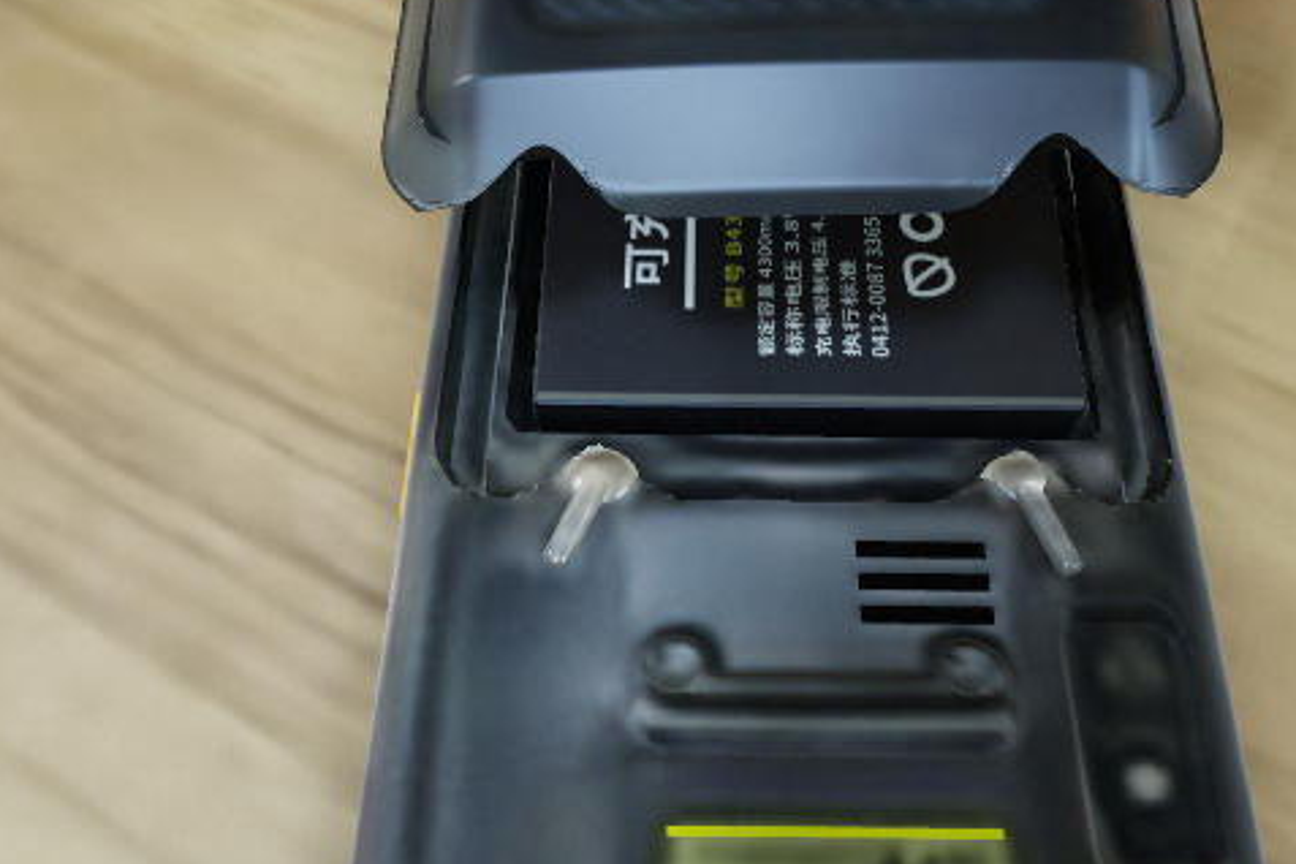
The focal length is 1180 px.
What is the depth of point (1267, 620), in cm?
12.0
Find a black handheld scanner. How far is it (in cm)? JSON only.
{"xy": [650, 811], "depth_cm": 8.1}
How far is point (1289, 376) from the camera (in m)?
0.133
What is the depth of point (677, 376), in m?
0.107
